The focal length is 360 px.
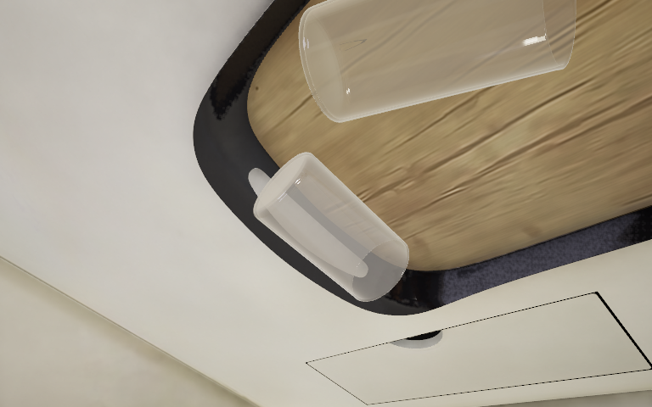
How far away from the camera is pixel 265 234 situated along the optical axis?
12.39 inches

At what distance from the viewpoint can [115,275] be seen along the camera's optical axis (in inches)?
20.33

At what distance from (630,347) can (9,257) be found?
0.815 meters

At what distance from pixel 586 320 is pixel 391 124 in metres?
0.291

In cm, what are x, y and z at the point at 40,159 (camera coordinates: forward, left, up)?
(38.6, 30.3, 4.6)

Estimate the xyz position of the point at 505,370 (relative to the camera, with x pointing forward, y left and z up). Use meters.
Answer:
(0.455, -0.224, -0.208)

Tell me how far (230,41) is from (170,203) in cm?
19.8

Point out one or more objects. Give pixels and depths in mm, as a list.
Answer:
- clear glass (353, 245): 272 mm

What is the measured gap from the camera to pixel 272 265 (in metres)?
0.419

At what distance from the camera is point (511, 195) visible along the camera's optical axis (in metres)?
0.279

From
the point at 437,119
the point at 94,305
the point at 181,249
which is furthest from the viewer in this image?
the point at 94,305

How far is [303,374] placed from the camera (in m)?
0.597

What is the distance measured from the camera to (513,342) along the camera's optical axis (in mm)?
414

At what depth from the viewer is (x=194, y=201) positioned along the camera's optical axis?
37.5 centimetres

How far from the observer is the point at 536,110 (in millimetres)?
234

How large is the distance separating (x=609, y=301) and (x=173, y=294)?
51.2cm

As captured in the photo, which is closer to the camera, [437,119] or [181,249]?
[437,119]

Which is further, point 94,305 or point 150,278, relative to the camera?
point 94,305
